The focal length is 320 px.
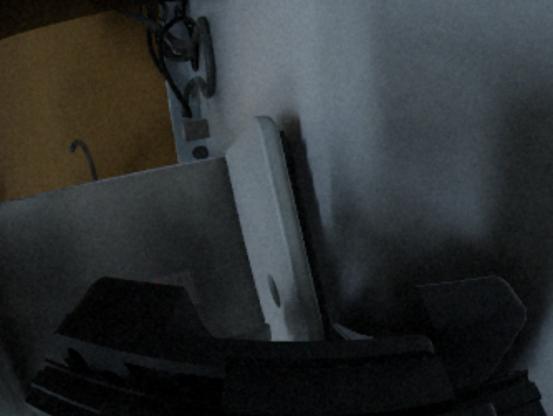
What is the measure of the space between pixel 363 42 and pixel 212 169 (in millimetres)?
153

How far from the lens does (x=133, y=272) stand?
201 millimetres

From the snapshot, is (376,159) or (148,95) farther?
(148,95)

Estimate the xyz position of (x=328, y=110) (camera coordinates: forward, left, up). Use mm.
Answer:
(115, -20, 37)

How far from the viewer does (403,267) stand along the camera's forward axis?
0.312 ft

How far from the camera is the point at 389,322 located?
0.359 ft

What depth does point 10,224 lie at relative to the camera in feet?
0.56

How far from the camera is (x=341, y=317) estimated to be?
15.1cm

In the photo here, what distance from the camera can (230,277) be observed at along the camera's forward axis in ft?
0.73

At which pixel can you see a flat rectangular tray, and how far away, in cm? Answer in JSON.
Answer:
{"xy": [292, 211], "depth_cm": 13.2}

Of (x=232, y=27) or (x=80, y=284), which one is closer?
(x=80, y=284)

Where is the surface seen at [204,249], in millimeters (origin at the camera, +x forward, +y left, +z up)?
(216, 50, -29)

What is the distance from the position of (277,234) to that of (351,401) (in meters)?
0.11

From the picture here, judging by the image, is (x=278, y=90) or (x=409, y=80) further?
(x=278, y=90)

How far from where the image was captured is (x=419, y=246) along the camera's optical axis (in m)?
0.09

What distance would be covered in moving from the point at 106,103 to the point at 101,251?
1.206 feet

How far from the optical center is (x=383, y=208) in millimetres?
98

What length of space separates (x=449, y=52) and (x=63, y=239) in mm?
235
